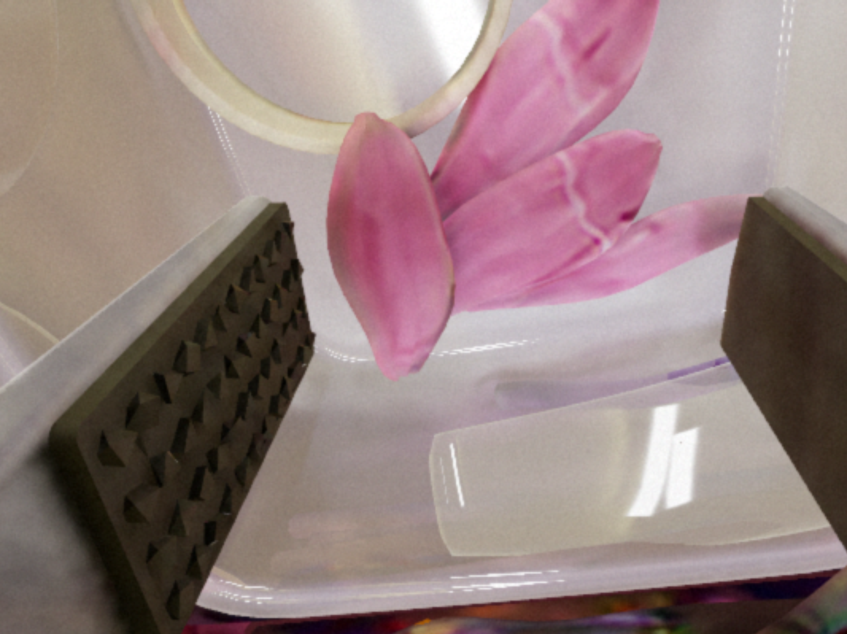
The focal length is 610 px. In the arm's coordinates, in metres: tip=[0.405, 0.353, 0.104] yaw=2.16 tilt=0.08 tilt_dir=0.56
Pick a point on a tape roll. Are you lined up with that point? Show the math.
Tape roll: at (177, 46)
Going straight down, the gripper lands at: (514, 219)
Offset right in the picture ≈ -0.049 m
Offset up in the picture ≈ 0.030 m
Picture right, in the arm's axes = (cos(yaw), sin(yaw)) = (cos(2.16), sin(2.16)) = (-0.556, 0.831)
Picture up, in the arm's axes = (-sin(yaw), cos(yaw)) = (-0.831, -0.556)
Move = offset right × picture right + offset up × picture up = -0.049 × (-0.556, 0.831) + 0.030 × (-0.831, -0.556) = (0.002, -0.057) m
Target = tip + move = (0.405, 0.353) + (0.002, -0.057) = (0.407, 0.296) m
Length of the move = √(0.002² + (-0.057)²) = 0.057 m
Lined up (within 0.02 m)? 0.057 ≥ 0.02, so no
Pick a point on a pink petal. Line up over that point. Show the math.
Pink petal: at (380, 201)
Going straight down, the gripper lands at: (514, 219)
Offset right in the picture ≈ -0.021 m
Offset up in the picture ≈ 0.009 m
Picture right, in the arm's axes = (cos(yaw), sin(yaw)) = (cos(2.16), sin(2.16)) = (-0.556, 0.831)
Picture up, in the arm's axes = (-sin(yaw), cos(yaw)) = (-0.831, -0.556)
Move = offset right × picture right + offset up × picture up = -0.021 × (-0.556, 0.831) + 0.009 × (-0.831, -0.556) = (0.004, -0.022) m
Target = tip + move = (0.405, 0.353) + (0.004, -0.022) = (0.409, 0.331) m
Length of the move = √(0.004² + (-0.022)²) = 0.022 m
Lined up before the move (within 0.02 m)? 0.022 ≥ 0.02, so no
